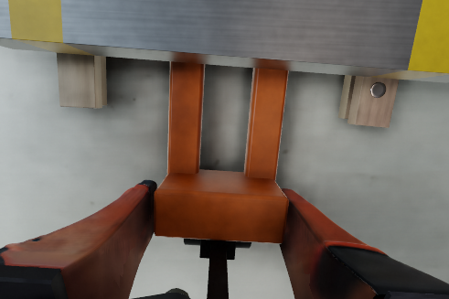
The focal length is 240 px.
### Relative to the hand, does the plain wooden stick @ (86,94) fall on the left or right?
Confirmed: left.

### How far would the fingers have to move in a straight line to touch the wooden stick @ (374,112)?
About 8.7 centimetres straight-line.

### How much more must the gripper move forward for its fingers to be level with the plain wooden stick @ (86,94)?
Looks like 1.4 centimetres.

